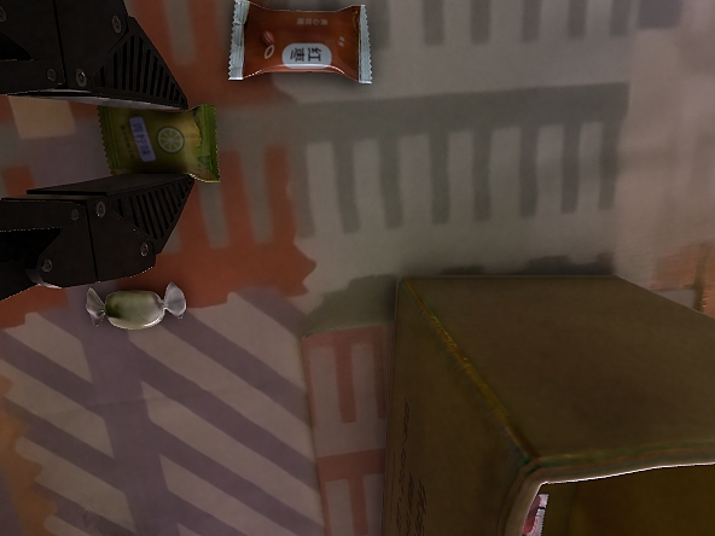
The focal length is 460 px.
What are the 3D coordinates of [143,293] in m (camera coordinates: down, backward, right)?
(0.013, -0.234, -0.110)

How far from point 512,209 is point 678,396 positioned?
0.135m

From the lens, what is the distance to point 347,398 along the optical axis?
27.5 centimetres

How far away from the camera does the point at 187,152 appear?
7.39 inches

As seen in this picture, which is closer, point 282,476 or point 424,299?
point 424,299

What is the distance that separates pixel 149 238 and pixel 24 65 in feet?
0.224

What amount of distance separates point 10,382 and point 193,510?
130mm

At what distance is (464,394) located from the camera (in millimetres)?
149

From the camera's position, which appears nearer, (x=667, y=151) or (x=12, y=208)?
(x=12, y=208)

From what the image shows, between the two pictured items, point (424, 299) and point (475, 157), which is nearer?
point (424, 299)

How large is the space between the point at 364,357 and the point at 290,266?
0.232 ft

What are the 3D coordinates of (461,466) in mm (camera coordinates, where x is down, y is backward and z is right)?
(65, -150, 34)

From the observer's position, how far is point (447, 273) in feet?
0.853

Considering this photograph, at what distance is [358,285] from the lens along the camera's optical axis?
25.6 cm

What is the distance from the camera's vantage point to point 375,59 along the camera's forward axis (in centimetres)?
22.3

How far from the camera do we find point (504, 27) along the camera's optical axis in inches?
8.91

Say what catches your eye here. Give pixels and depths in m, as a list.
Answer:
- twist wrapped candy (144, 304): 0.232 m
- olive green candy packet (172, 135): 0.184 m
- red candy packet (311, 36): 0.203 m

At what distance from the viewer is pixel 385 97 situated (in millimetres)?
229
